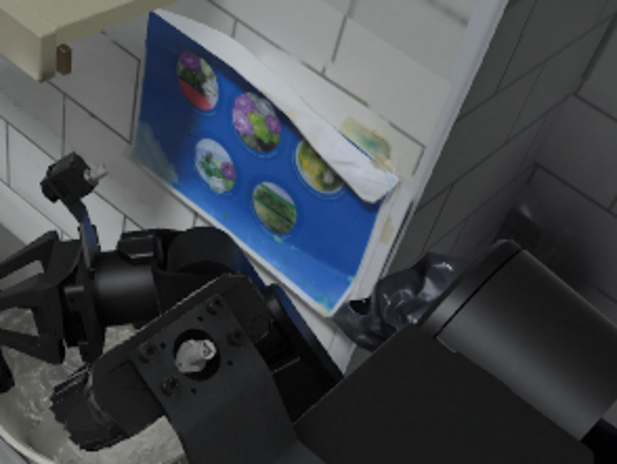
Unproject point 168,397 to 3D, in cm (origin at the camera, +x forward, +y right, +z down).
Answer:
(33.4, -5.2, 6.2)

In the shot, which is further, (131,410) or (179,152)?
(179,152)

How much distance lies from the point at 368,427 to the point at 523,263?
0.507 ft

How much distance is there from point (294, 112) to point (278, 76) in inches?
1.68

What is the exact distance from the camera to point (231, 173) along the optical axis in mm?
874

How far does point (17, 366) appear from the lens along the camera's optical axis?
0.968 metres

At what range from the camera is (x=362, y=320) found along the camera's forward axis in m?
0.810

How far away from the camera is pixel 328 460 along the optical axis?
0.377 m

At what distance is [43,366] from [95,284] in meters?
0.403

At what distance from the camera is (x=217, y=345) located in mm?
355

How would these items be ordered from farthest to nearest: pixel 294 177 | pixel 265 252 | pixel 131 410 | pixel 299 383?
pixel 265 252 → pixel 294 177 → pixel 299 383 → pixel 131 410

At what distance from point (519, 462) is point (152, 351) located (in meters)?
0.177

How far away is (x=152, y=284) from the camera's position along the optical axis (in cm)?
65.2

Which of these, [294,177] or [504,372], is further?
[294,177]

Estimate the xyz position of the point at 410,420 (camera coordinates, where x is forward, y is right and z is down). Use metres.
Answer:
(0.403, 0.046, 0.086)

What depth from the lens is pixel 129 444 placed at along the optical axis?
101.0cm

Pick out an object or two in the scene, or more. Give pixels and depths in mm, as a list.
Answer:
- blue poster (227, 139): 856 mm

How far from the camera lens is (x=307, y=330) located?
2.367ft
